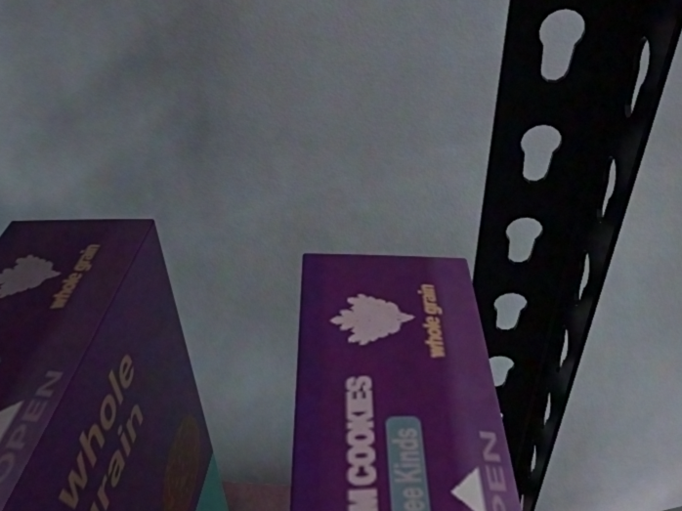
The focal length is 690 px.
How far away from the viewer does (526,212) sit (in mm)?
228

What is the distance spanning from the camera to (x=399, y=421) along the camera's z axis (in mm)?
147

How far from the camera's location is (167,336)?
226 millimetres

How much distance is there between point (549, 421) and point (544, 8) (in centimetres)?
15.4

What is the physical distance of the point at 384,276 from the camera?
18.1 cm

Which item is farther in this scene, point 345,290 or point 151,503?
point 151,503

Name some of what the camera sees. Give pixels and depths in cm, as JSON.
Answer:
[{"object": "purple box", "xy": [412, 469], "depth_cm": 13.9}]

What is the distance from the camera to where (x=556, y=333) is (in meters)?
0.255

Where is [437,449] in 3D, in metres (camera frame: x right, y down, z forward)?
(0.020, 0.040, 0.142)

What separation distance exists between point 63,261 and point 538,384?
0.188 meters

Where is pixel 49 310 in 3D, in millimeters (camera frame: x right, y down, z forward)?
(-74, 14, 182)

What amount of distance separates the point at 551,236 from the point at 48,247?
15.8 cm

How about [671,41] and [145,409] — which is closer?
[671,41]

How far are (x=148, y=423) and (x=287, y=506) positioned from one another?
15.2cm

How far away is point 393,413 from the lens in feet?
0.487

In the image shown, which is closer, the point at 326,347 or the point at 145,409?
the point at 326,347

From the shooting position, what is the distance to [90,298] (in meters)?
0.184

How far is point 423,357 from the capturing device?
16.0 centimetres
